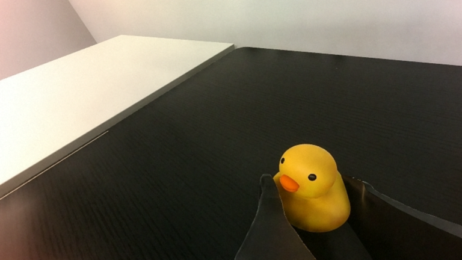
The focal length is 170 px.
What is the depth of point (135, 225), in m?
0.150
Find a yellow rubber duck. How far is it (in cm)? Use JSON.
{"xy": [304, 193], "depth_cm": 8.7}
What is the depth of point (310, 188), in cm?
8.4
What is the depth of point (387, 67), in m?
0.250
